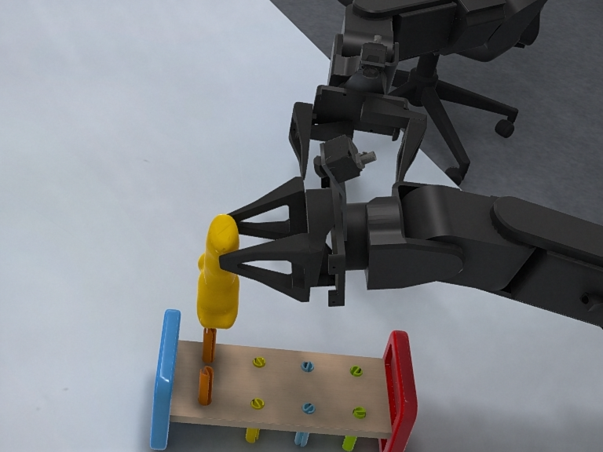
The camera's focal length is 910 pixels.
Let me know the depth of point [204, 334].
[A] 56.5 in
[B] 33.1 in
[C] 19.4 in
B
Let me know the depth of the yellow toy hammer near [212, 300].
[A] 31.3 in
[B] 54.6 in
A
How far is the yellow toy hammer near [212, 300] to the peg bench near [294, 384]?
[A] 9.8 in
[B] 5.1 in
B
